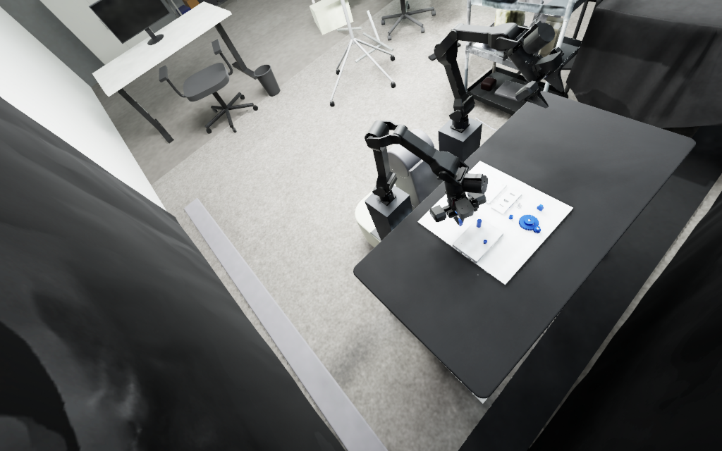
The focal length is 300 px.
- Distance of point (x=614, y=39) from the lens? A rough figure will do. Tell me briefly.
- 1.7 m.
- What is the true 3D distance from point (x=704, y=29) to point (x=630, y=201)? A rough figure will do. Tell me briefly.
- Roughly 1.1 m.
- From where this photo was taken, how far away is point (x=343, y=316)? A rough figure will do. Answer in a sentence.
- That's 1.9 m.
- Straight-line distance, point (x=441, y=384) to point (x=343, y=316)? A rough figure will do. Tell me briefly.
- approx 0.7 m
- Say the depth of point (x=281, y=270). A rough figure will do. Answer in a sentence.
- It's about 2.2 m away.
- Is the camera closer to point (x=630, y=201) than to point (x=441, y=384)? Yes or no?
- Yes
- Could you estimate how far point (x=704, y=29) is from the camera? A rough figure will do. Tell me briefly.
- 1.4 m, roughly.
